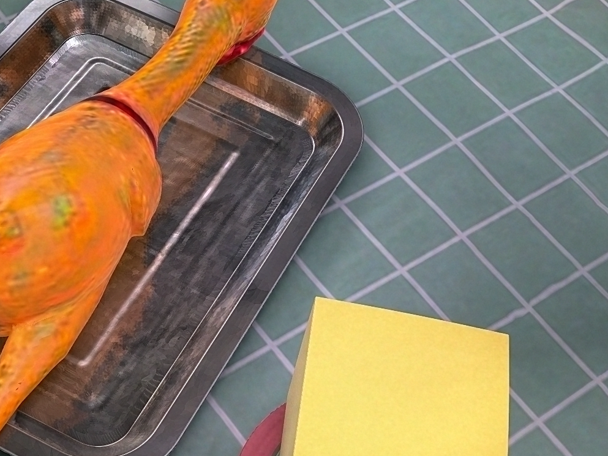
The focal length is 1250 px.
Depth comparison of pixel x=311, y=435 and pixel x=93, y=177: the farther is pixel x=93, y=177.
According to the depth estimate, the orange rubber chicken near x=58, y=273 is 19.0 in from the camera.
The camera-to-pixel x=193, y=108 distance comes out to 25.0 in.
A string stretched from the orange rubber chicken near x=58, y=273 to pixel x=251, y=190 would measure 5.8 in.
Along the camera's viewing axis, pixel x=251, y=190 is 23.9 in out.
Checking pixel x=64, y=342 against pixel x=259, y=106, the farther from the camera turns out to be pixel x=259, y=106.
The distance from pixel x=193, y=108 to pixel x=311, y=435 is 10.6 in.
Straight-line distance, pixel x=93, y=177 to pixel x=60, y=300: 2.0 in.
